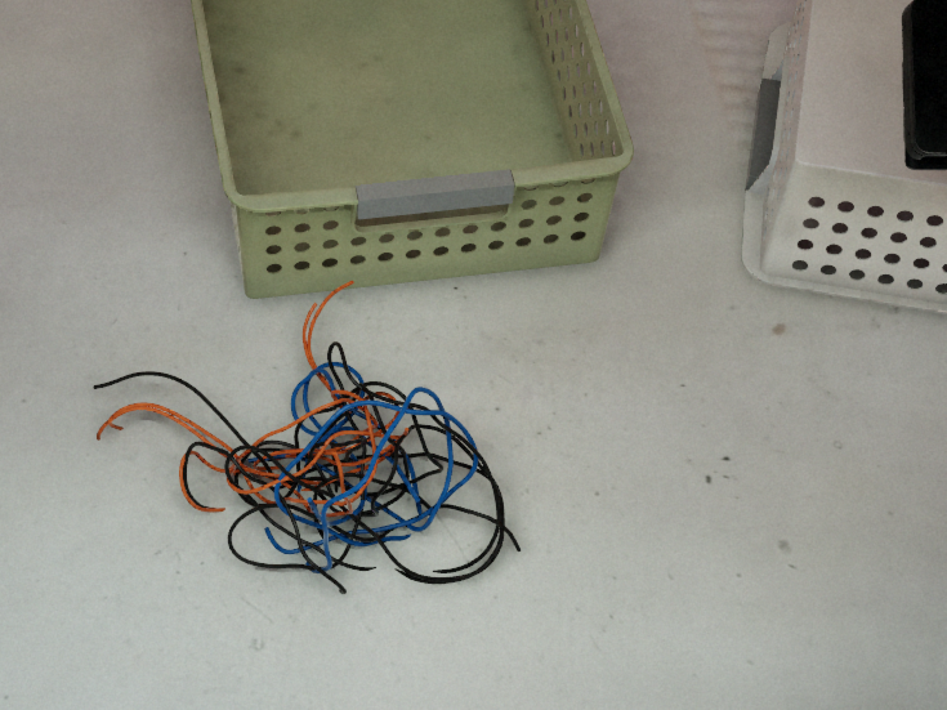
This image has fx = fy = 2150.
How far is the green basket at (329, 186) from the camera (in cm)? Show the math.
True size ≈ 21.0 cm
Edge pixels: (212, 134), (615, 90)
Size in pixels = sqrt((615 - 212)^2 + (134 - 90)^2) = 405 px
Depth = focal length * true size / size in pixels = 2150 * 21.0 / 405 = 111.5 cm
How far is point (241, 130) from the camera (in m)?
1.21
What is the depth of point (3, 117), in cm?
122.3
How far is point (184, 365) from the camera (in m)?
1.11
